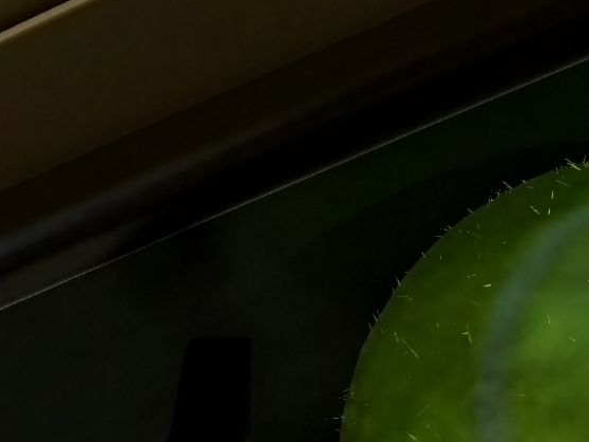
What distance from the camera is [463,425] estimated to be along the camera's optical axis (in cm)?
12.6

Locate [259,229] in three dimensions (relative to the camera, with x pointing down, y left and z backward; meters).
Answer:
(0.001, 0.004, -0.153)

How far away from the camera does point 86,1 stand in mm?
120

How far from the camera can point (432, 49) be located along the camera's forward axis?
0.082 meters

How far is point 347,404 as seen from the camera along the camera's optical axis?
146 millimetres

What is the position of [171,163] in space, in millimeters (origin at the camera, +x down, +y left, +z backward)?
(-3, 7, -84)

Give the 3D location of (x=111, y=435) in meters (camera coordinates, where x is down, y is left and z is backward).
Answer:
(0.027, 0.023, -0.178)

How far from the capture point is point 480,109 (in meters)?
0.146

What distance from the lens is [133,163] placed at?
0.280 feet

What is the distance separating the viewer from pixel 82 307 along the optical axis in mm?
157

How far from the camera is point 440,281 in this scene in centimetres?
13.8

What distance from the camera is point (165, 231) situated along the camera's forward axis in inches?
3.42
